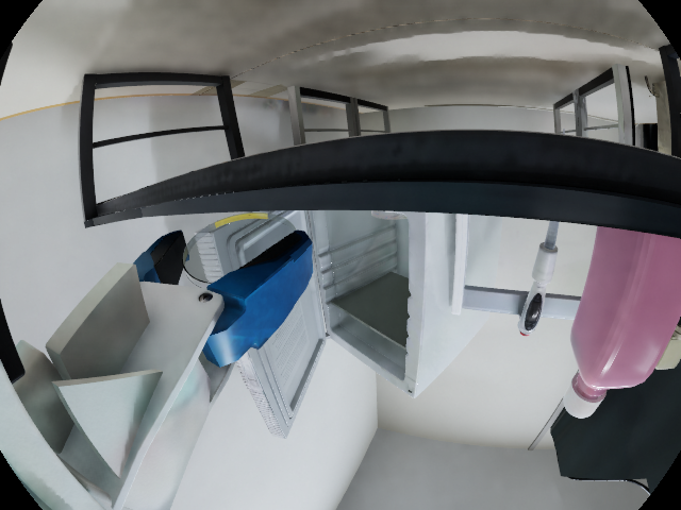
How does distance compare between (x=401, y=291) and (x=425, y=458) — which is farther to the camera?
(x=425, y=458)

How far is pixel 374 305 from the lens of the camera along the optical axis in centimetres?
66.7

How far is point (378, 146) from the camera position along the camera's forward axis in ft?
0.203

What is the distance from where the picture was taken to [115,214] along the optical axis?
15.2cm

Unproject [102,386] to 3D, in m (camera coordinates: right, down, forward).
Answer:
(-0.061, 0.034, 0.045)

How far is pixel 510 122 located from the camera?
0.738 m

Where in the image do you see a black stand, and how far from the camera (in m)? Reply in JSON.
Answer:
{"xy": [333, 173], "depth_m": 0.070}

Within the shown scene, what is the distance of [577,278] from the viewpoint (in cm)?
79.9

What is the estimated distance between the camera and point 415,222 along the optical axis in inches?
14.90

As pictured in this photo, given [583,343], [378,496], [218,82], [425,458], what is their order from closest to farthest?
[583,343] < [218,82] < [378,496] < [425,458]

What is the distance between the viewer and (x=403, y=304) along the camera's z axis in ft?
2.153

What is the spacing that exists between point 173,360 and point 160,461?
38mm

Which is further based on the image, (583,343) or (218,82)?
(218,82)

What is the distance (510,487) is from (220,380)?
1.959 meters

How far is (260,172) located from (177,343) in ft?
0.227

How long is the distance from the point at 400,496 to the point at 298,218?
168.6 centimetres

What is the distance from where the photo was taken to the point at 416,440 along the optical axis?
150.9cm

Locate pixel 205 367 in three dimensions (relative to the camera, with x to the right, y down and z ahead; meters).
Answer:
(-0.064, 0.054, 0.111)
